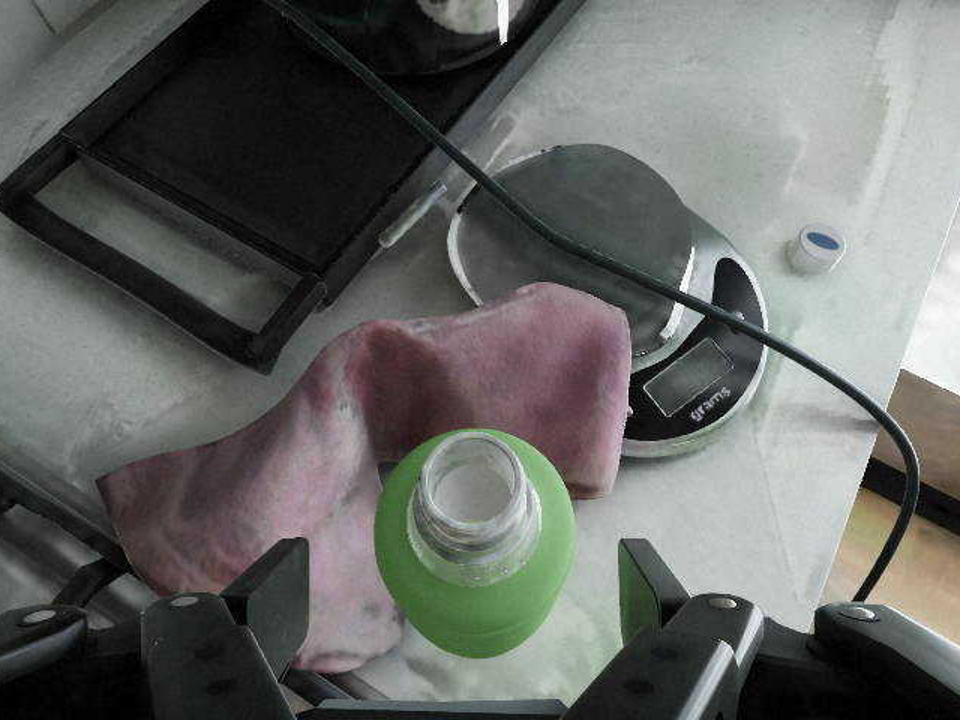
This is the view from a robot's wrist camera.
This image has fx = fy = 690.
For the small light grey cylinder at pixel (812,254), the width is 29 millimetres.
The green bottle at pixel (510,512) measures 63 millimetres across.
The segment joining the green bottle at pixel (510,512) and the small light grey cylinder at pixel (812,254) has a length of 339 millimetres.
